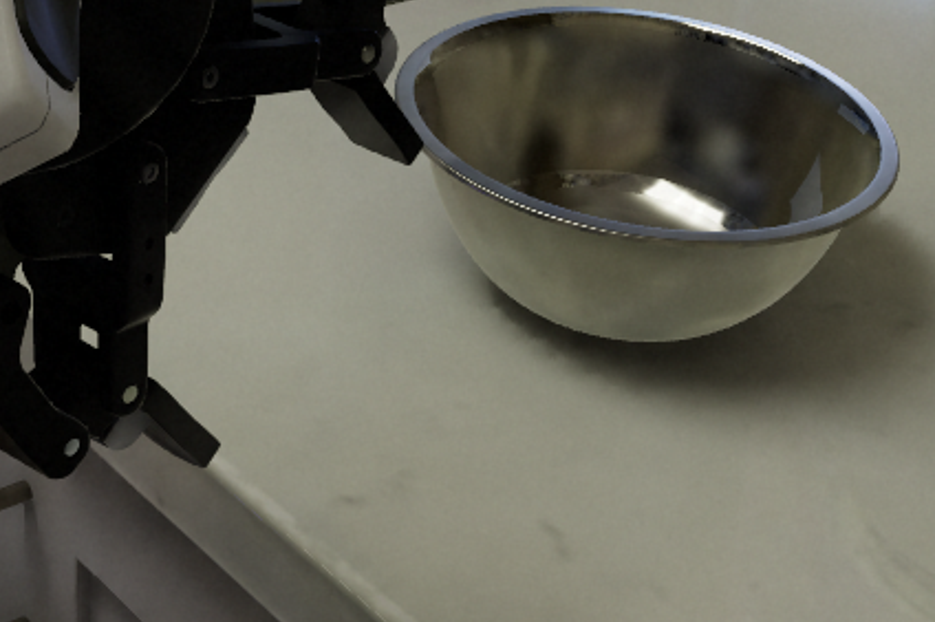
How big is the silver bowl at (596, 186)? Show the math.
Physical size ≈ 17.8 cm
Opposite edges: (432, 174), (896, 174)
Size in the image = 896 − 432 = 464 px
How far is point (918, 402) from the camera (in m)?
0.808
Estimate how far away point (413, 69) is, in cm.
83.0
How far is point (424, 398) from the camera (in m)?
0.775
